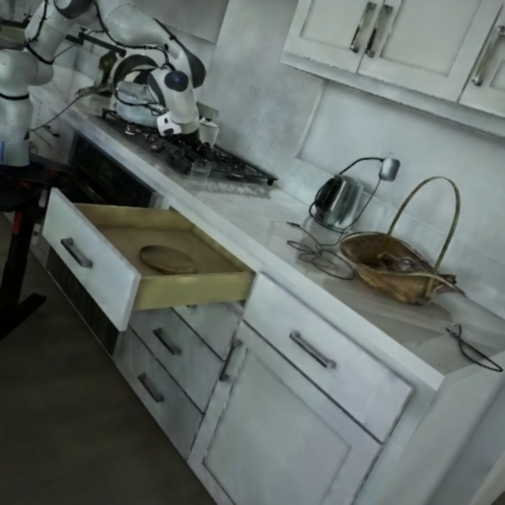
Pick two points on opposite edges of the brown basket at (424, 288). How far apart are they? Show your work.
Physical span: about 29.3 cm
Edges: (339, 248), (450, 239)
Span in the image = sqrt((450 - 339)^2 + (248 - 239)^2) = 111 px
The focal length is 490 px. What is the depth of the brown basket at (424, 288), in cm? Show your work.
Depth = focal length * physical span / span in the image = 490 * 29.3 / 111 = 129.3 cm
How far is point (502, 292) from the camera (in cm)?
151.4
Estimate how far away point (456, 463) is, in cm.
164.0
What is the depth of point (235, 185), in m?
1.932
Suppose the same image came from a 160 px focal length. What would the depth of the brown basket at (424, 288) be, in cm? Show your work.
Depth = focal length * physical span / span in the image = 160 * 29.3 / 111 = 42.2 cm
